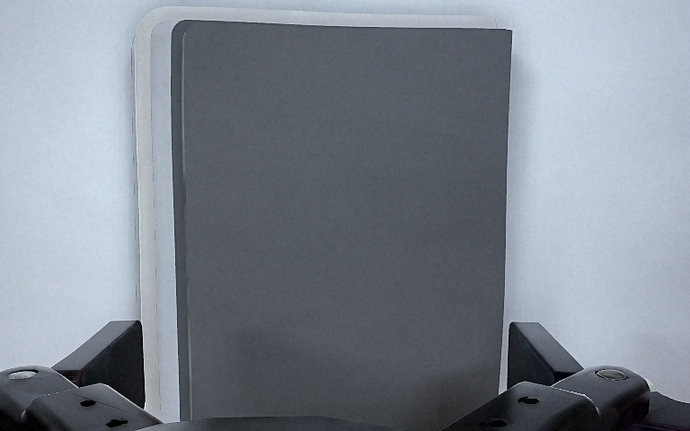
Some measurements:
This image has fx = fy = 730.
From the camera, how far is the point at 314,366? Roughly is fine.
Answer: Estimated at 0.19 m.
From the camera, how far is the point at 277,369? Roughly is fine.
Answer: Estimated at 0.19 m.
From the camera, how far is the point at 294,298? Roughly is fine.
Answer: Estimated at 0.19 m.
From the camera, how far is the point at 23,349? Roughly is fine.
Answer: Estimated at 0.22 m.
